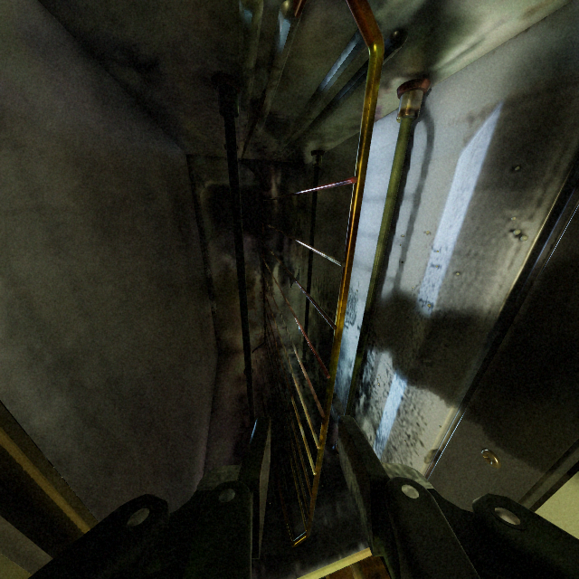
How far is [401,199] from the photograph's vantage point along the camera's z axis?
134mm

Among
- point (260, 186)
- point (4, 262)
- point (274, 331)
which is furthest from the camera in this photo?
point (274, 331)

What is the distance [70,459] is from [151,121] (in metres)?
0.20

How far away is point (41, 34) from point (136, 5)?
32 mm

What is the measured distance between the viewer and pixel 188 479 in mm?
163

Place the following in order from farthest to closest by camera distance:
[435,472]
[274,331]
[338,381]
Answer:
[274,331] → [338,381] → [435,472]

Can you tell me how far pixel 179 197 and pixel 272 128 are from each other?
0.12 meters

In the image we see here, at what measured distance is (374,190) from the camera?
15.9cm

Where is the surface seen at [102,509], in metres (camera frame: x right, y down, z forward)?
(-0.070, 0.082, 0.072)

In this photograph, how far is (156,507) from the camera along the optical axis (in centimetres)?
4.6

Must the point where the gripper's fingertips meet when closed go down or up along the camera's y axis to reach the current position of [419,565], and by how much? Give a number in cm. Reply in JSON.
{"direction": "up", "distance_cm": 2.0}

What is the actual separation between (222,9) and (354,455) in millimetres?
163

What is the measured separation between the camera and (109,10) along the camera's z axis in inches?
2.62

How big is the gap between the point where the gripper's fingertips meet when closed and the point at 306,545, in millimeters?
161

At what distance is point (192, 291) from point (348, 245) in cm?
20.6

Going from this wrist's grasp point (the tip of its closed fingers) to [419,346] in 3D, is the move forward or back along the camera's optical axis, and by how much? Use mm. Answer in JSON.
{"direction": "forward", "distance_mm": 30}

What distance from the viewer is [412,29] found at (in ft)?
0.23

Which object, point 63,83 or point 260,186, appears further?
point 260,186

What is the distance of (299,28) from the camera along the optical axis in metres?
0.07

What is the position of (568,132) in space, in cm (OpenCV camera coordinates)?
(9.0, -5.1, 6.3)

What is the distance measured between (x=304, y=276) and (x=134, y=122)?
0.854ft

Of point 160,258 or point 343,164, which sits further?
point 343,164

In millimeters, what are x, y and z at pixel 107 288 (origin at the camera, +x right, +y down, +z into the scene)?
(-80, -1, 85)

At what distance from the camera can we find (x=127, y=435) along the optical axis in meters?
0.09

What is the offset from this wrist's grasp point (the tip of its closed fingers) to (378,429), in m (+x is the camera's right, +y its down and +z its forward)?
(0.074, 0.057, 0.083)

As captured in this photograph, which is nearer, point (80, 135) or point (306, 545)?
point (80, 135)

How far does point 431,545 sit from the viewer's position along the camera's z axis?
3.9 centimetres
